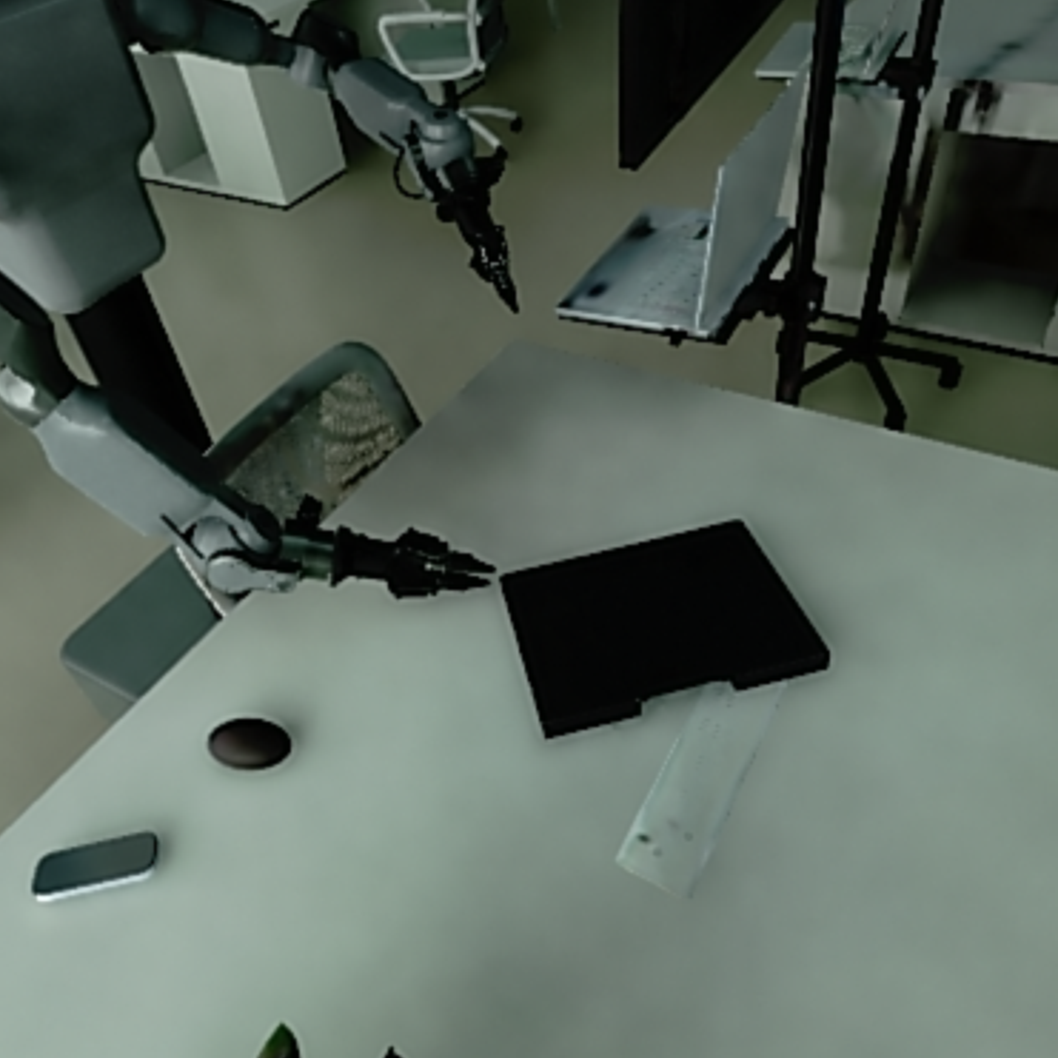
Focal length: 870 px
(1) Whats the length of the black rectangular slab at (754, 625)
(Unit: cm)
Solution: 32.4cm
(2) Work out how far the small dark rounded block at (84, 871) is from the mouse at (246, 742). (Unit: cm)
Solution: 19.2cm
(3) From the camera, how far is the mouse at (246, 742) in cm?
Solution: 94.2cm
(4) Guess how far the black rectangular slab at (754, 625) is from the lens. (Unit: cm)
Solution: 98.8cm
